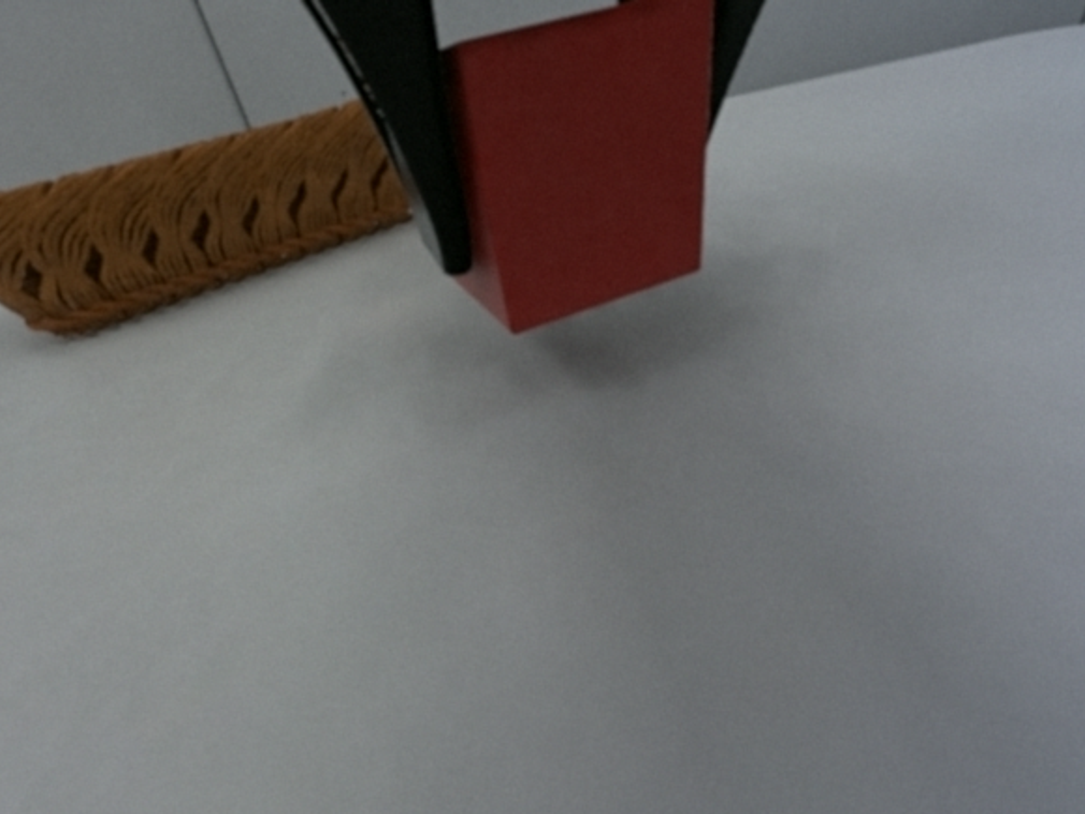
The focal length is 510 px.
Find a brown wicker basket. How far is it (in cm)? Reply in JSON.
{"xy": [285, 184], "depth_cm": 25.8}
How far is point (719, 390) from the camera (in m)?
0.114
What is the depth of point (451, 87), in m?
0.083
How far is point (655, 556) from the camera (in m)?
0.081
